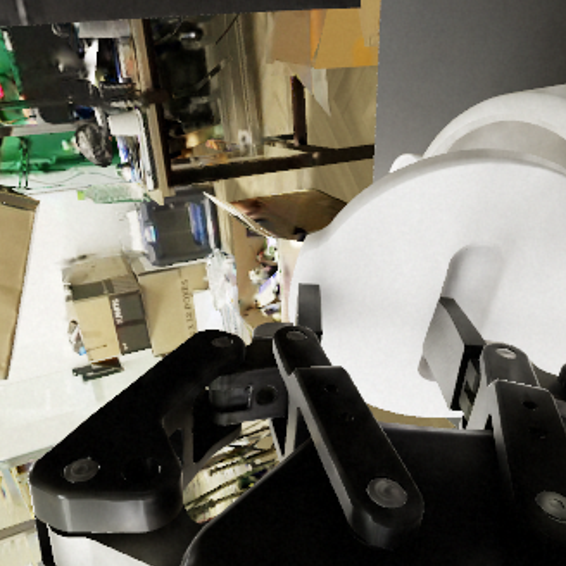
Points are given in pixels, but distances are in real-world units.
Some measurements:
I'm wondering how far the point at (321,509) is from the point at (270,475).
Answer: 1.2 centimeters
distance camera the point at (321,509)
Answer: 7.5 centimeters
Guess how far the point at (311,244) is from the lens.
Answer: 16.3 centimeters
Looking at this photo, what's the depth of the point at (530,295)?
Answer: 15.7 centimeters
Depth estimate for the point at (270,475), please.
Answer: 8.3 centimeters
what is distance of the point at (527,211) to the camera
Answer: 14.3 centimeters
